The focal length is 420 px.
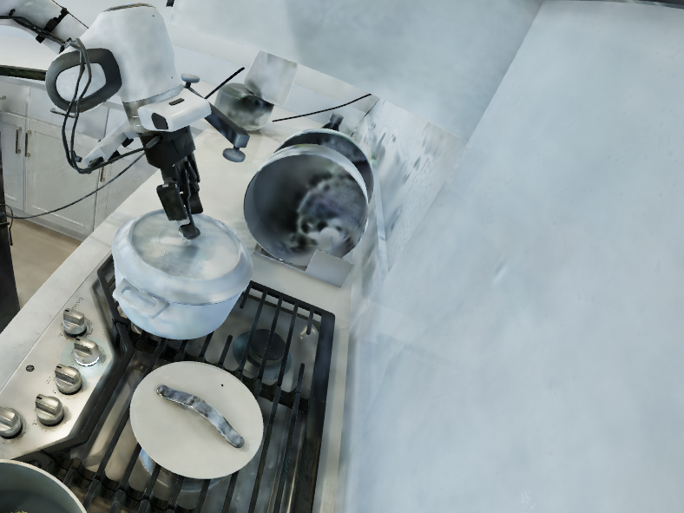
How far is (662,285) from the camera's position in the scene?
243 mm

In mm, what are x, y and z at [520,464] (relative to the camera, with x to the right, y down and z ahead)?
(154, 163, 300)

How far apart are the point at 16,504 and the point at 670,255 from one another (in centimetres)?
68.5

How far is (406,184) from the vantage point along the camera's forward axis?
1.063 metres

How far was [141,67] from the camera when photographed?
454 mm

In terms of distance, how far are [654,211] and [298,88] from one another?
2.130 meters

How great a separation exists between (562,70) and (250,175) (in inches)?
42.54

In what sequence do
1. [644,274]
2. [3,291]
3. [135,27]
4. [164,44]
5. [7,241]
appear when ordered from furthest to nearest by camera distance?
[7,241]
[3,291]
[164,44]
[135,27]
[644,274]

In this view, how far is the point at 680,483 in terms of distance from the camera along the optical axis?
0.164 meters

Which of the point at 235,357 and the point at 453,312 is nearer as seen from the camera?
the point at 453,312

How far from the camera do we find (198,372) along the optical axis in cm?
61.2

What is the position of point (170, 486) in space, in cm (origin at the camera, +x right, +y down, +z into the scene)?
(-24.2, 33.3, 51.2)

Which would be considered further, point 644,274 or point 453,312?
point 453,312

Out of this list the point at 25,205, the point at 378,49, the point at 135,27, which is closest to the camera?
the point at 135,27

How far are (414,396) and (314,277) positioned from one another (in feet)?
1.859

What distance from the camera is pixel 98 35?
16.54 inches

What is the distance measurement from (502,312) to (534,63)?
38.1 cm

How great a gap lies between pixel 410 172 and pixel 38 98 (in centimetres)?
172.3

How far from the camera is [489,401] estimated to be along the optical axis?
0.382 metres

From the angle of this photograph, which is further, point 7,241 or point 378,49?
point 7,241

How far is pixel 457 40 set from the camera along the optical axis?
2.024ft

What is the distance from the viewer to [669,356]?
21.5 cm

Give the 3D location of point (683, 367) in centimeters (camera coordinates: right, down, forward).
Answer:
(21.8, 5.8, 20.1)
